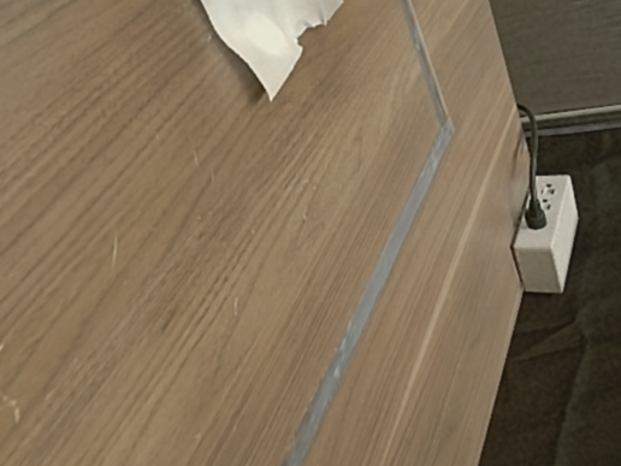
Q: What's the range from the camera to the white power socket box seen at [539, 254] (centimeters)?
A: 75.8 cm from the camera.
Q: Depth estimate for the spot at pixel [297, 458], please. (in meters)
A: About 0.412 m from the camera.
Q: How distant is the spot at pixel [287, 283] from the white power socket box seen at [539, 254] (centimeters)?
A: 44.5 cm
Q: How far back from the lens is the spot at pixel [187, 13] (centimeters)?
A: Roughly 33.3 cm from the viewpoint.
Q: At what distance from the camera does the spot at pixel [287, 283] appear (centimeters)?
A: The camera is 40.5 cm from the spot at pixel [287, 283].
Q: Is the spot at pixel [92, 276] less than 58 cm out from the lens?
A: yes
